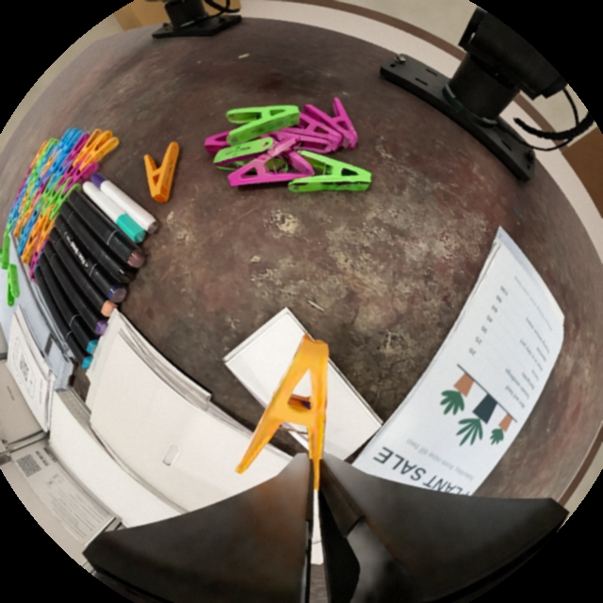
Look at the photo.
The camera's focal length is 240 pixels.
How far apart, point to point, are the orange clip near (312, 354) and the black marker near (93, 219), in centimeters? 21.9 cm
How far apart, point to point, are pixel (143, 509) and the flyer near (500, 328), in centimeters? 34.6 cm
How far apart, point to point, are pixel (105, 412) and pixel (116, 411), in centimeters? 1.6 cm
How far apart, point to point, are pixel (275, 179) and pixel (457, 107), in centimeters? 20.0 cm
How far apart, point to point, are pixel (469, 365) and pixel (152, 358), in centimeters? 23.2 cm
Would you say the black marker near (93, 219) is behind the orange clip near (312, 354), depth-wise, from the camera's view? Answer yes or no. yes
